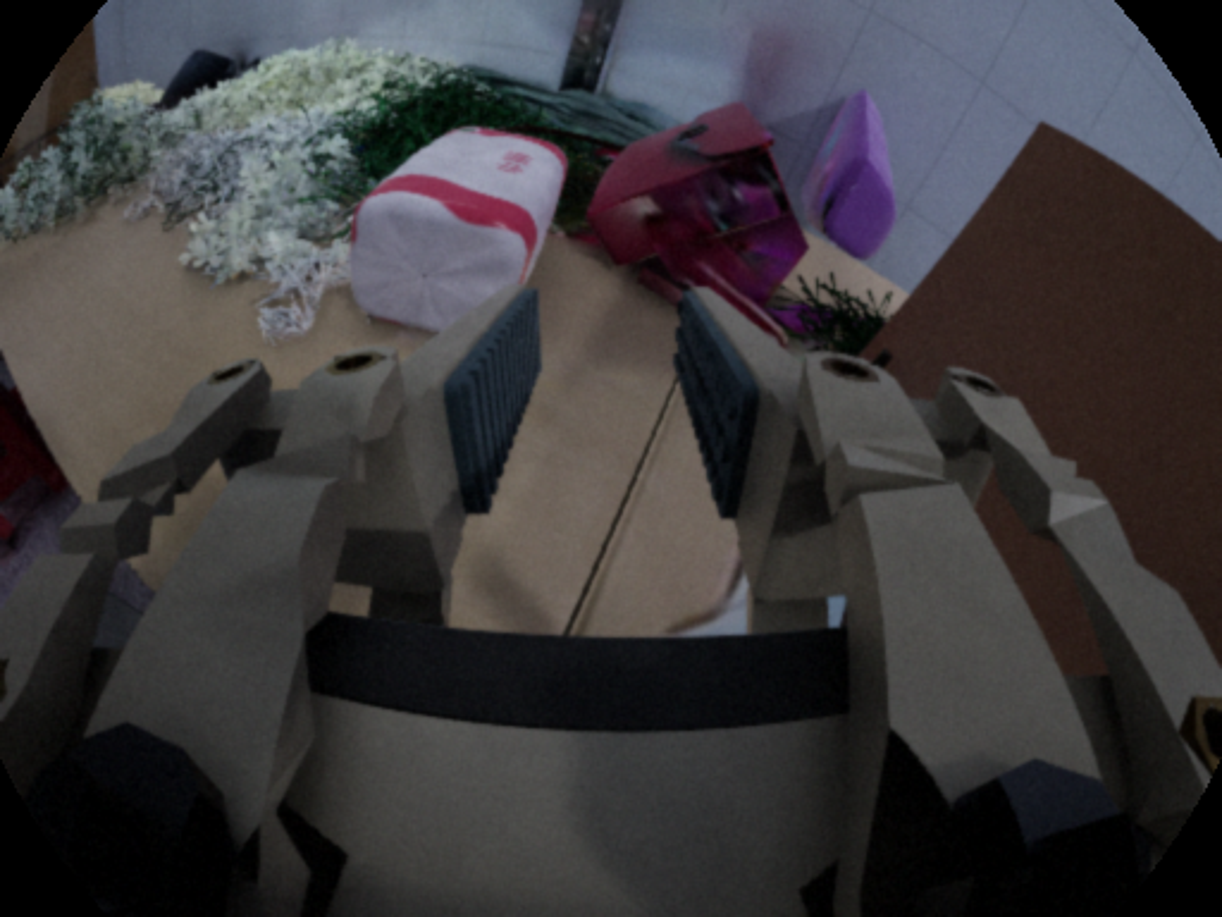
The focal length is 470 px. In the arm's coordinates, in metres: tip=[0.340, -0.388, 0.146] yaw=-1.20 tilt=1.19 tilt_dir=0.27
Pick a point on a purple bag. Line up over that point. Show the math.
Purple bag: at (848, 228)
Spot straight below the gripper: (536, 549)
Gap right in the picture ≈ 0.190 m
Gap up in the picture ≈ 0.235 m
Picture right, in the arm's axes = (cos(yaw), sin(yaw)) = (cos(-1.20), sin(-1.20)) = (0.362, -0.932)
Picture up, in the arm's axes = (-sin(yaw), cos(yaw)) = (0.932, 0.362)
Move = gap right · picture right + gap up · picture up = 0.190 · (0.362, -0.932) + 0.235 · (0.932, 0.362) = (0.288, -0.092) m
Goal = tip + move = (0.340, -0.388) + (0.288, -0.092) = (0.628, -0.480) m
Length of the move = √(0.288² + (-0.092)²) = 0.302 m
Already lined up (within 0.02 m)? 0.302 ≥ 0.02, so no
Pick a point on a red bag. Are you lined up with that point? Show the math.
Red bag: at (745, 247)
Spot straight below the gripper: (536, 549)
Gap right in the picture ≈ 0.117 m
Gap up in the picture ≈ 0.225 m
Picture right, in the arm's axes = (cos(yaw), sin(yaw)) = (cos(-1.20), sin(-1.20)) = (0.362, -0.932)
Picture up, in the arm's axes = (-sin(yaw), cos(yaw)) = (0.932, 0.362)
Move = gap right · picture right + gap up · picture up = 0.117 · (0.362, -0.932) + 0.225 · (0.932, 0.362) = (0.252, -0.028) m
Goal = tip + move = (0.340, -0.388) + (0.252, -0.028) = (0.592, -0.416) m
Length of the move = √(0.252² + (-0.028)²) = 0.254 m
Lined up (within 0.02 m)? 0.254 ≥ 0.02, so no
